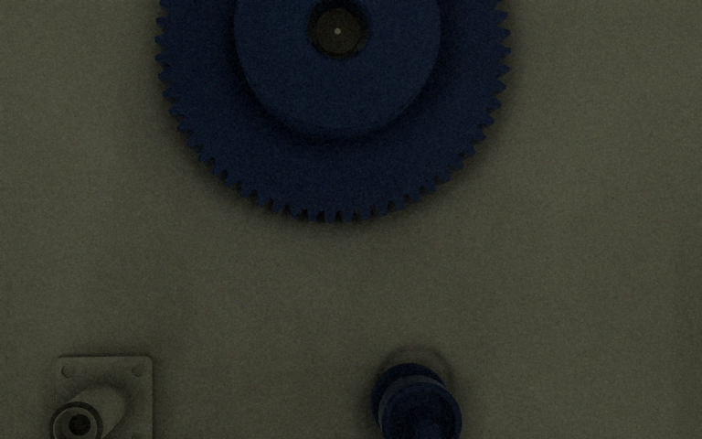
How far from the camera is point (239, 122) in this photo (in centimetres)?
11.9

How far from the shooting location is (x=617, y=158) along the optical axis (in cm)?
13.3

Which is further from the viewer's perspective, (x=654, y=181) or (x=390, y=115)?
(x=654, y=181)

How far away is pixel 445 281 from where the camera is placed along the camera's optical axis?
13.1 cm

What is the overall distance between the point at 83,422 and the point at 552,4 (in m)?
0.11

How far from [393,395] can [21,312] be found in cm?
6.9

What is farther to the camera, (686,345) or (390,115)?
(686,345)

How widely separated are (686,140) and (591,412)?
0.06 metres

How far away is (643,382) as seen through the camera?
0.436 ft

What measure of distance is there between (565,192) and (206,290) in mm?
71

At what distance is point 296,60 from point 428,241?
1.70 inches

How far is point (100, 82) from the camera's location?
12.7 centimetres

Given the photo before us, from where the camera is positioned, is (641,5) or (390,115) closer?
(390,115)

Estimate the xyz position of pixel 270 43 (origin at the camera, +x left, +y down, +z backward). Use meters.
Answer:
(0.013, -0.028, -0.109)

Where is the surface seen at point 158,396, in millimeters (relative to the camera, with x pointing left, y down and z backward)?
(35, 33, -127)

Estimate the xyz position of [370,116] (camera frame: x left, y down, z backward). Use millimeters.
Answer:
(-3, -16, -110)

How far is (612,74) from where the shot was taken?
13.4 centimetres

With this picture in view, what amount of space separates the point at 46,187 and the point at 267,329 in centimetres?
4.8

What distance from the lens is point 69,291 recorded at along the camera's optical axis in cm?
12.6

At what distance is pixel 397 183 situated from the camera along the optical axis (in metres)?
0.12

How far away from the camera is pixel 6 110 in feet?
0.41
